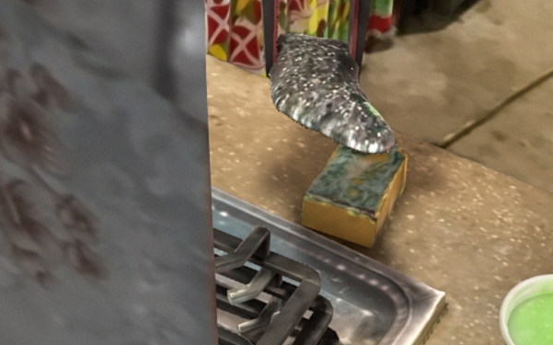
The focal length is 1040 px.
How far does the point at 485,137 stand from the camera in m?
2.484

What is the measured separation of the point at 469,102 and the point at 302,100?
1.898m

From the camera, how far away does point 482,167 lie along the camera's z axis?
1.081 m

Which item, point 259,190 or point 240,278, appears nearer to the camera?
point 240,278

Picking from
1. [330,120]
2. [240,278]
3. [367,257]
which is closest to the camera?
[330,120]

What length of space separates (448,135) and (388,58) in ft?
1.114

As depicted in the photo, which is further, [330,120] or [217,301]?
[217,301]

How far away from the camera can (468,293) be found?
0.948 metres

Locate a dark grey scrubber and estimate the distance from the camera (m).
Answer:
[328,69], 0.769 m

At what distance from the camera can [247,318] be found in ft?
2.951

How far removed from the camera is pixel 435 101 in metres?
2.586

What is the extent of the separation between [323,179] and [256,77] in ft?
0.776

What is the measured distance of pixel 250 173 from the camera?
106.4 centimetres

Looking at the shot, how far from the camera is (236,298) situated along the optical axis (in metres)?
0.805

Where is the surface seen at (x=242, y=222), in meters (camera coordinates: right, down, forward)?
(-0.032, 0.047, 0.988)

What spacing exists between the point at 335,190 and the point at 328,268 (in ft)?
0.257

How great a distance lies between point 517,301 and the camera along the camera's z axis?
890 millimetres

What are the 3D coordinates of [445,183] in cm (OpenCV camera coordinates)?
(17.3, 1.1, 106.1)
